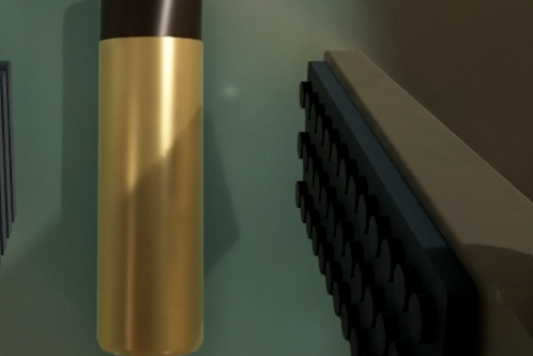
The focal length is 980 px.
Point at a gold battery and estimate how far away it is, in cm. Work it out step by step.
Position in the image: (146, 235)
Edges: (98, 164), (203, 164)
Size in the image = 203 - 98 = 105 px
Physical size ≈ 1.4 cm
Depth = focal length * physical size / size in the image = 980 * 1.4 / 105 = 13.1 cm
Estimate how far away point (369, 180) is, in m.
0.081
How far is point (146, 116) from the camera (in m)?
0.124
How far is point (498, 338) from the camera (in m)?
0.056
